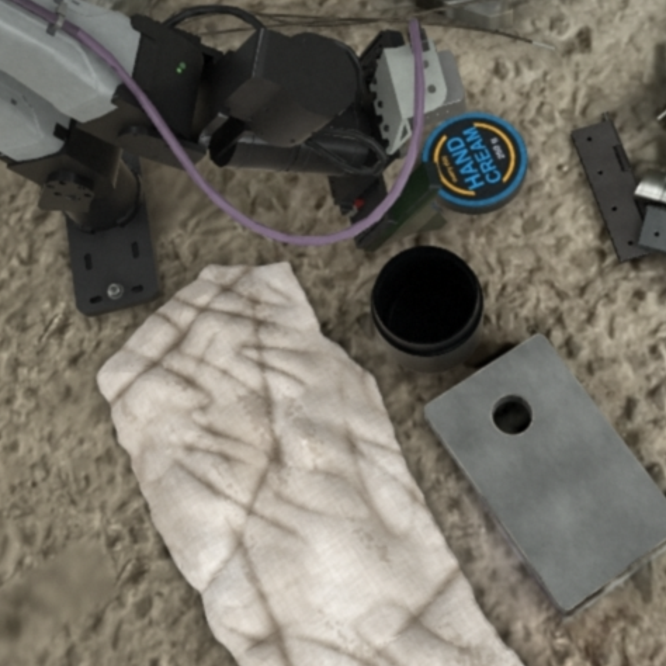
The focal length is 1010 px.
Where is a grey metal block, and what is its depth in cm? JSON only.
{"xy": [550, 477], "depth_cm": 73.3}
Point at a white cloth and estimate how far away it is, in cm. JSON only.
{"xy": [233, 370], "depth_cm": 78.0}
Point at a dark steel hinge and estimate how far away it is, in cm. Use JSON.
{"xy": [613, 174], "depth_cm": 83.1}
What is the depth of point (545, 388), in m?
0.757
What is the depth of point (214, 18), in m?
0.938
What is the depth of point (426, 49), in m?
0.694
